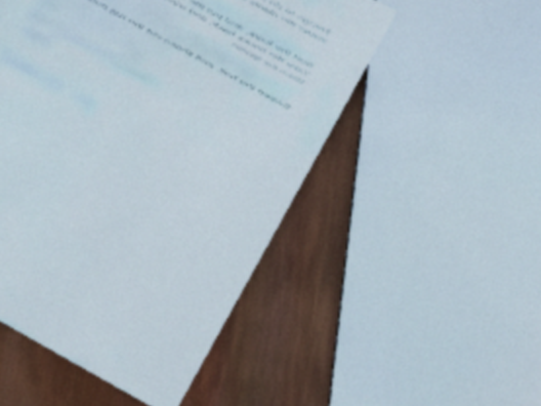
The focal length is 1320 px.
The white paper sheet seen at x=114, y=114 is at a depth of 772 millimeters.
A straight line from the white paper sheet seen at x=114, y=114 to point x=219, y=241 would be 97 millimeters long.
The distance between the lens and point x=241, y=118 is 779 millimeters.
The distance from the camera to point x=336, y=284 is 766 millimeters.
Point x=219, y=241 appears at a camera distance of 762 millimeters.
